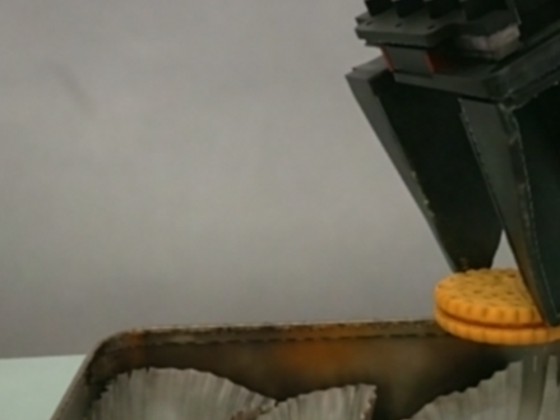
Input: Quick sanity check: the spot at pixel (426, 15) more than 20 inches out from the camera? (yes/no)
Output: no
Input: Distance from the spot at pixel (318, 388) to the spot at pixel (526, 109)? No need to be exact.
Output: approx. 6 inches
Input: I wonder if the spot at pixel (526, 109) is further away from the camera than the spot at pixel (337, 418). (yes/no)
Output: no
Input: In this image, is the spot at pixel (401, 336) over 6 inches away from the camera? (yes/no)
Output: yes
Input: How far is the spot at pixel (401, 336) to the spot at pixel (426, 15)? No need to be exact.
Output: approx. 5 inches
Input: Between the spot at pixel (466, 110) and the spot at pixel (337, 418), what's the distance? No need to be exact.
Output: approx. 6 inches
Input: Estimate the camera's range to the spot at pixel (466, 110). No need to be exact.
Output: approx. 10 inches
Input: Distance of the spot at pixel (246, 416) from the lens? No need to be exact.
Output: approx. 14 inches
